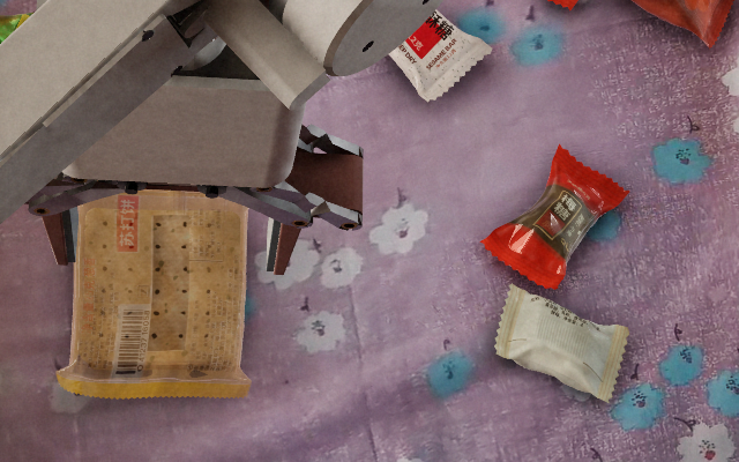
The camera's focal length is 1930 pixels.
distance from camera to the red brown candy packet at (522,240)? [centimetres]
From the lens, the red brown candy packet at (522,240) is about 83.2 cm away.
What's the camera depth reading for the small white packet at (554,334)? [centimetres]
In this image, the depth of the small white packet at (554,334) is roughly 81.6 cm.
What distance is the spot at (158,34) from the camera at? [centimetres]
The scene depth at the spot at (158,34) is 46.1 cm.
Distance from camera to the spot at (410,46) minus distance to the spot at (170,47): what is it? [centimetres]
From the viewpoint, the spot at (410,46) is farther than the spot at (170,47) by approximately 39.0 cm.
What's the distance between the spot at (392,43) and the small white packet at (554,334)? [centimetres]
A string stretched from the spot at (392,43) to the small white packet at (554,334) would measure 35.3 cm.
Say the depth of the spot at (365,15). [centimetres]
The spot at (365,15) appears at a camera distance of 45.1 cm.
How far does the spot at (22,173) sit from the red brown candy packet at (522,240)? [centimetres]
The actual distance between the red brown candy packet at (522,240) and the spot at (22,173) is close to 39.4 cm.
